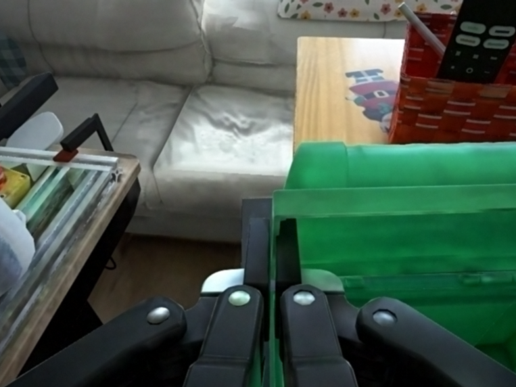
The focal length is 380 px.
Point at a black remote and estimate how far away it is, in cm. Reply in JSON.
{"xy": [488, 39], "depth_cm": 24.1}
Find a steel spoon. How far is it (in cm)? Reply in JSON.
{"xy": [405, 11], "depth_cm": 33.2}
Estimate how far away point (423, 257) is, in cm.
18.3
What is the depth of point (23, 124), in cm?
81.8
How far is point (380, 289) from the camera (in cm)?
18.1
